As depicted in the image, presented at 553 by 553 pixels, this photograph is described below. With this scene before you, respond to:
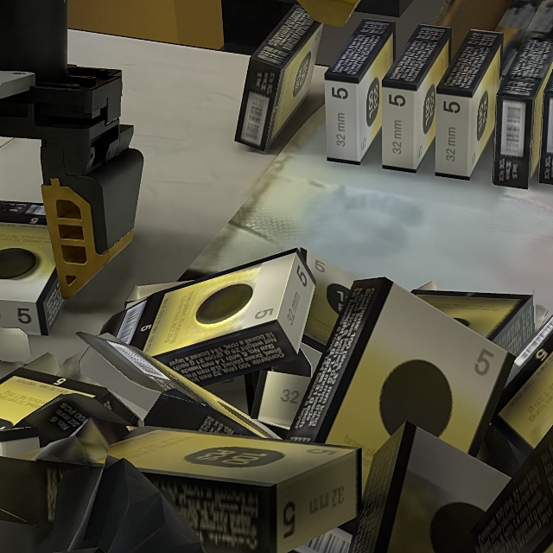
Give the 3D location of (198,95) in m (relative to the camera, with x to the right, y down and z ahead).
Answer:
(-0.043, -0.100, 0.839)

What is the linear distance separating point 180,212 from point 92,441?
0.359m

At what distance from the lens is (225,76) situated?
0.857 meters

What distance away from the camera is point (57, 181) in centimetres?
62.5

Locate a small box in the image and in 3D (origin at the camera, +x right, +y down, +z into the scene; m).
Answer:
(296, 37), at (0.010, -0.122, 0.775)

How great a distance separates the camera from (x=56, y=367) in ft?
1.897

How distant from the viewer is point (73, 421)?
489mm

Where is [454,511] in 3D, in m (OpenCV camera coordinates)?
(0.045, 0.059, 0.383)

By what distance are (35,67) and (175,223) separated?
12.9 cm

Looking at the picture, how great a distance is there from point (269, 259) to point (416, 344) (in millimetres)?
176

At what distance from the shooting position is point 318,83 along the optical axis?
844 mm

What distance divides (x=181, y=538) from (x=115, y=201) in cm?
33.8

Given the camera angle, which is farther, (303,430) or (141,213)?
(141,213)

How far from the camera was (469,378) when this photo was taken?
43.9 cm

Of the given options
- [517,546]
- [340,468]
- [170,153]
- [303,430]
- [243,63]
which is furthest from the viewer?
[243,63]

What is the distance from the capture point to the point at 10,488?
1.259ft

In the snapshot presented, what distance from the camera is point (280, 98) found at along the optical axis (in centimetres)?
76.8
